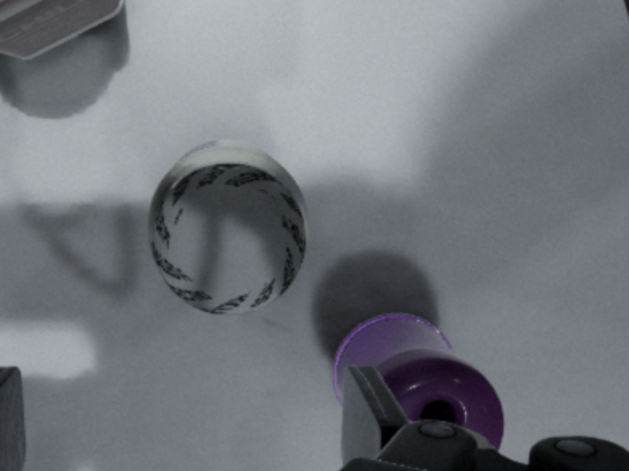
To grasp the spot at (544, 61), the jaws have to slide right.
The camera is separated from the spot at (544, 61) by 27 centimeters.
